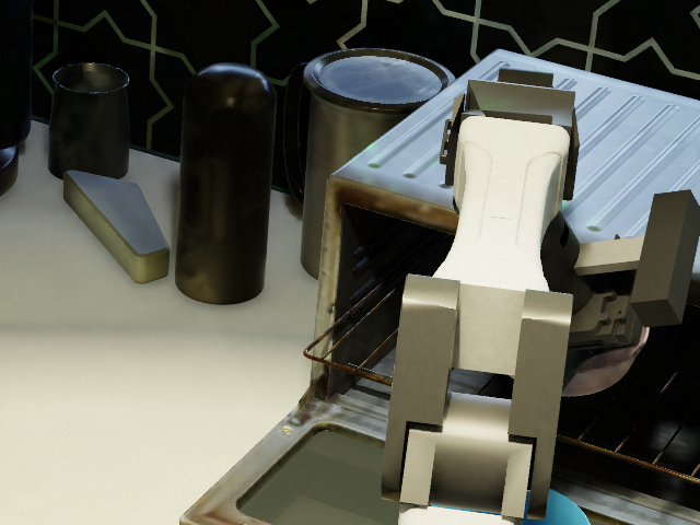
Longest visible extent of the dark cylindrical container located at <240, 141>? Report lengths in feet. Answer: Approximately 0.7 feet.
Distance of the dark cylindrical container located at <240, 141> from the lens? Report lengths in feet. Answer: Approximately 6.8 feet.
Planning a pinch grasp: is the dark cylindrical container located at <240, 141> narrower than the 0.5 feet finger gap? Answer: Yes.
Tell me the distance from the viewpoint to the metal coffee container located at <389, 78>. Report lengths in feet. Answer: Approximately 7.1 feet.
